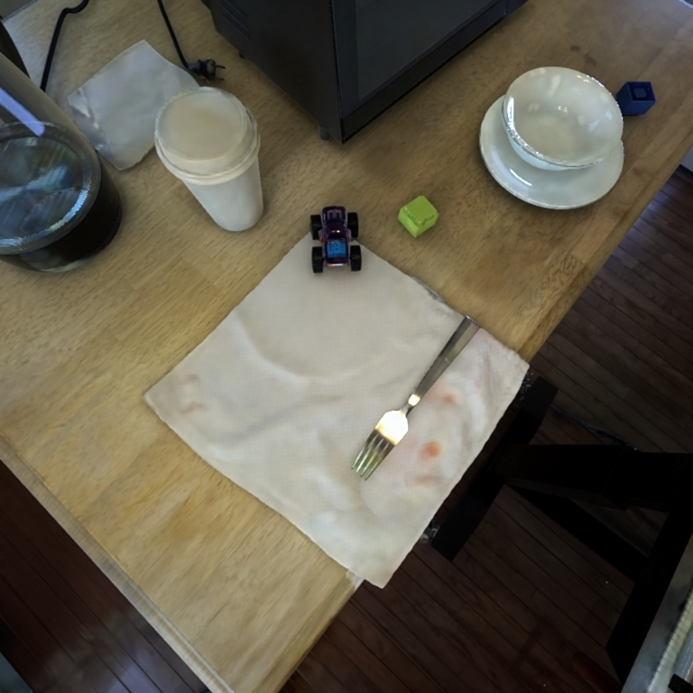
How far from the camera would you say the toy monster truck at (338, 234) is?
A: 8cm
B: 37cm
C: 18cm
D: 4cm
B
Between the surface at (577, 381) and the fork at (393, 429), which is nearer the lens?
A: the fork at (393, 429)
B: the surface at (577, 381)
A
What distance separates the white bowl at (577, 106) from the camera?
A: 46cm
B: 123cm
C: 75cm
A
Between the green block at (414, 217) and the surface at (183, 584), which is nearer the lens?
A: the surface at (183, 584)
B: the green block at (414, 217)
A
